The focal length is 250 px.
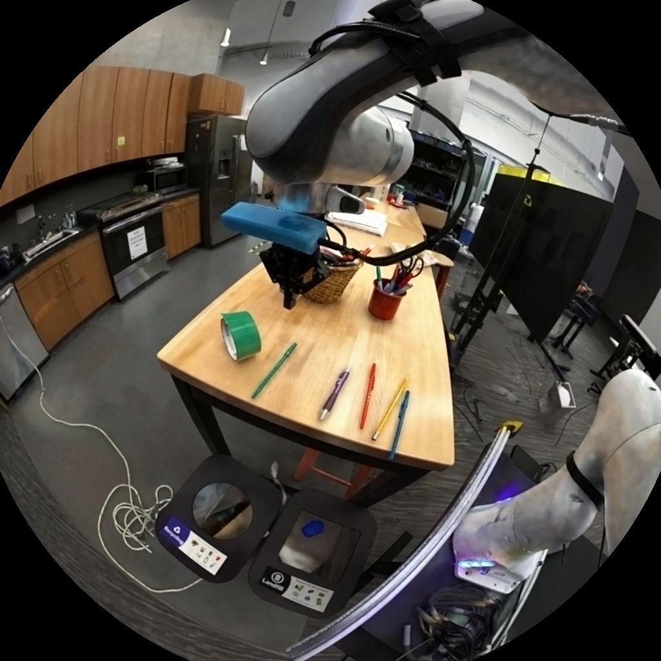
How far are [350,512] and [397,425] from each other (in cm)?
46.2

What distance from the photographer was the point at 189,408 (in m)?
0.530

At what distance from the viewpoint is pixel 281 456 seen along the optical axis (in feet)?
4.061

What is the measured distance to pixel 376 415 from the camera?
41.1 cm

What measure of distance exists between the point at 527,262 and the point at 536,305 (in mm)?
336

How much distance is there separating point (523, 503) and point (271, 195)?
1.830 feet

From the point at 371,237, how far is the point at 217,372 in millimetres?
1025

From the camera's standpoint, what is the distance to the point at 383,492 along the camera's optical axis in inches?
20.68

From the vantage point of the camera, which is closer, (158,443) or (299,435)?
(299,435)

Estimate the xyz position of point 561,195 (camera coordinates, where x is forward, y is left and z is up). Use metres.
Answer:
(0.851, -1.383, 0.804)

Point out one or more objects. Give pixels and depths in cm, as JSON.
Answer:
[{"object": "recycling bin", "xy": [181, 527], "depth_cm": 46.6}, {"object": "green tape", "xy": [233, 323], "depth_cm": 39.9}, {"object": "landfill waste bin", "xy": [315, 559], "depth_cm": 62.5}, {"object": "stool", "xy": [361, 474], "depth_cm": 86.9}, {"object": "red mug", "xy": [379, 305], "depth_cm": 60.8}]

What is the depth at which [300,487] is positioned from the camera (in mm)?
1119

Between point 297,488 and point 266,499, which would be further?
point 297,488

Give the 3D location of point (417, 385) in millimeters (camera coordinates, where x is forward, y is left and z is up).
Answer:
(481, -179, -113)

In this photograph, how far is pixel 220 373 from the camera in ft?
1.358

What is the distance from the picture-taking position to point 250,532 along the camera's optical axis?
518 mm

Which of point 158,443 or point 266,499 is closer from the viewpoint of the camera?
point 266,499

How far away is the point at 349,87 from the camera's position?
9.8cm
